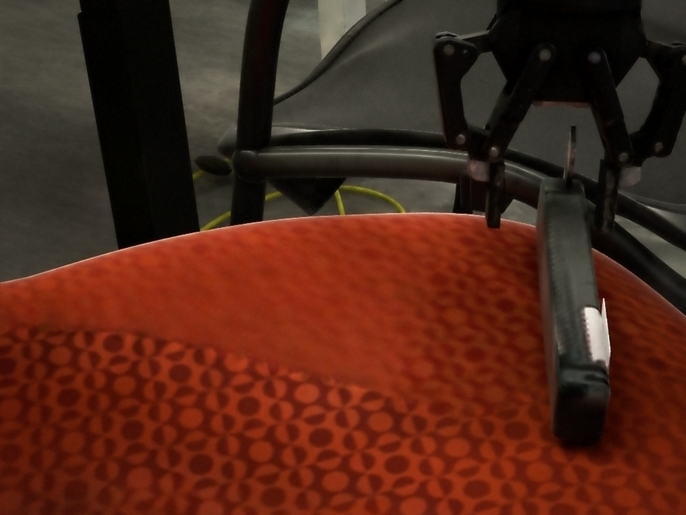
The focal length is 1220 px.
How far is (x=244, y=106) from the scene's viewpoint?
2.831 feet

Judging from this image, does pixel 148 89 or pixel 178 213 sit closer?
pixel 148 89

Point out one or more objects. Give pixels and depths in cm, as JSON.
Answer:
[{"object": "dark grey bar", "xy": [564, 299], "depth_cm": 60.8}]

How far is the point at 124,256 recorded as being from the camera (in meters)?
0.711

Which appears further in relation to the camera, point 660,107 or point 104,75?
point 104,75

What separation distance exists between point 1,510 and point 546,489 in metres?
0.258

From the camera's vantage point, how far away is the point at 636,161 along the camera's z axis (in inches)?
25.81

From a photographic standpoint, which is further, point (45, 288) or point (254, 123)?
point (254, 123)

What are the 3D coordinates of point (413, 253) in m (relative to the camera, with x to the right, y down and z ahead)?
(0.040, -0.003, 0.703)

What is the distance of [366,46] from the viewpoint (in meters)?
1.171

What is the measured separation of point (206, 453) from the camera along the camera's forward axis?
0.606 m

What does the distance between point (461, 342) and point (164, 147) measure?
0.650 m

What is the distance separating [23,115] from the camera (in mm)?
2192

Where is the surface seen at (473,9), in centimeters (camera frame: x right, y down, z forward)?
(12.7, -24.0, 118.1)

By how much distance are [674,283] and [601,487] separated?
27.4 centimetres

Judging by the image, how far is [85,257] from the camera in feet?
5.710

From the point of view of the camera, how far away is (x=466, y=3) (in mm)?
1198

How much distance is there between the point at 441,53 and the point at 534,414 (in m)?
0.190
